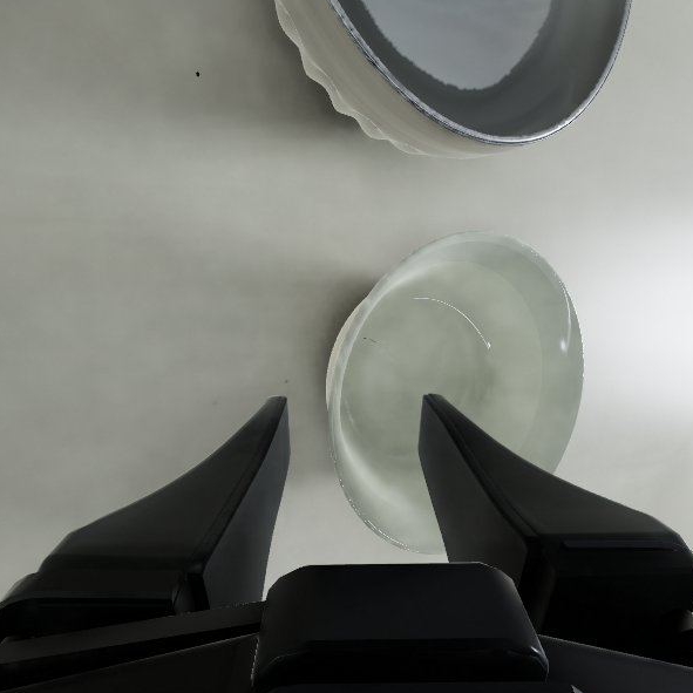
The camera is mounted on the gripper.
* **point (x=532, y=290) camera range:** 16.2 cm
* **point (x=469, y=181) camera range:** 19.5 cm
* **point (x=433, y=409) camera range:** 10.4 cm
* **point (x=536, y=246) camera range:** 22.2 cm
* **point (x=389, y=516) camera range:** 14.2 cm
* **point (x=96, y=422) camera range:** 13.9 cm
